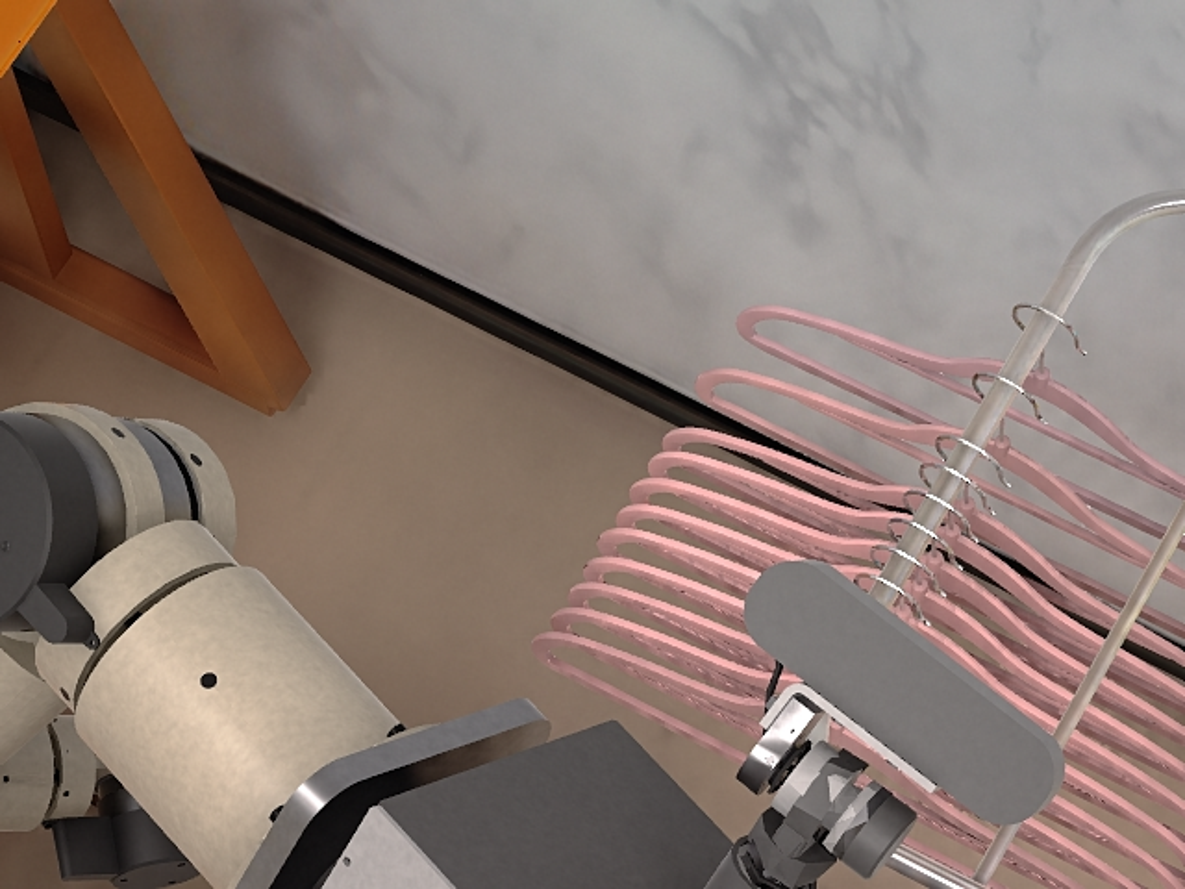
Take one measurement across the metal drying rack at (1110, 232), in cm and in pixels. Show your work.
True size ≈ 10.5 cm
Edge pixels: (1040, 300), (1172, 189)
Apparent size = √((1172 − 1040)² + (300 − 189)²) = 172 px
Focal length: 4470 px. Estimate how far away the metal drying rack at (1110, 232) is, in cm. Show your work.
Distance from the camera = focal length × true size / apparent size = 4470 × 10.5 / 172 = 272.9 cm
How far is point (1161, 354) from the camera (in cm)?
297.8
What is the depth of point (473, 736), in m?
2.10
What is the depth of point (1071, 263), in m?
2.55
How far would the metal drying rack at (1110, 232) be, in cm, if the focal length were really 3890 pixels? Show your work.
Distance from the camera = focal length × true size / apparent size = 3890 × 10.5 / 172 = 237.5 cm
